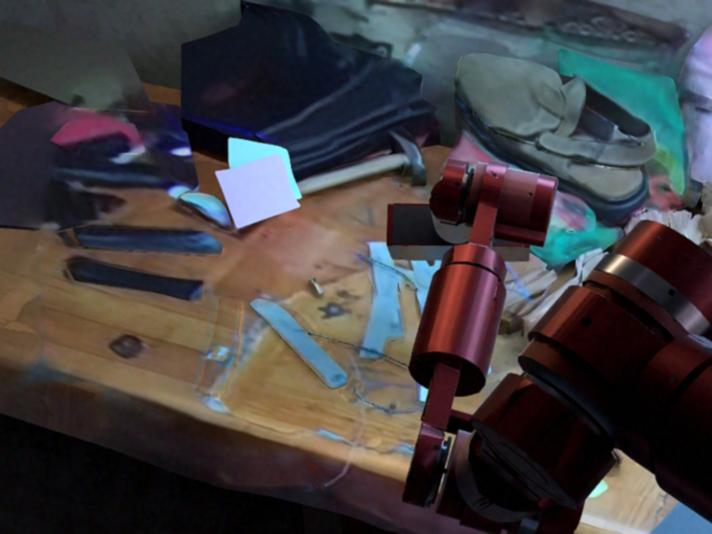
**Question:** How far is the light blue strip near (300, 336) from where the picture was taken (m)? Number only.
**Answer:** 1.82

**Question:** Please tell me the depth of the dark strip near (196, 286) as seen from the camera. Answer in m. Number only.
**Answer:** 1.91

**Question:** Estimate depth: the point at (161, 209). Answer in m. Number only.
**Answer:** 2.05

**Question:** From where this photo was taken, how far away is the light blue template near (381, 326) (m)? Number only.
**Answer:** 1.83

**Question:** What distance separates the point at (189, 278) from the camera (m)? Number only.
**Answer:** 1.92

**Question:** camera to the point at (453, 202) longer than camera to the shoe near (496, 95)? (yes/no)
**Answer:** no

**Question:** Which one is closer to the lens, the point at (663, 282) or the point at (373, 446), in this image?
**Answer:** point at (663, 282)

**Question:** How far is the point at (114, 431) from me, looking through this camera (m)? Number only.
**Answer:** 1.79

